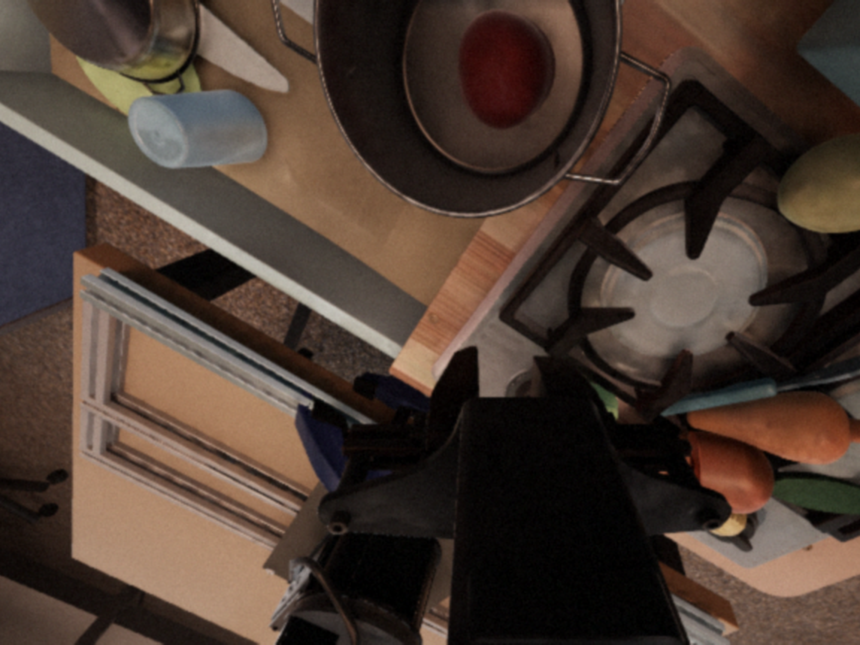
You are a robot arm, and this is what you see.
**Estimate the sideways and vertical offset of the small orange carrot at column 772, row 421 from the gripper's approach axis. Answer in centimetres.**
12.5 to the right / 3.6 down

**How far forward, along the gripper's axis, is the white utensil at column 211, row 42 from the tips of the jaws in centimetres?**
18.4

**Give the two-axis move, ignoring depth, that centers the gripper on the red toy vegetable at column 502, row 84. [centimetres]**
0.3 to the left / 9.9 up

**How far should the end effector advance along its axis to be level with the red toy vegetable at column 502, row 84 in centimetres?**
2.9

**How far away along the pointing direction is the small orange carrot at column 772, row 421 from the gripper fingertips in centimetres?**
1.0

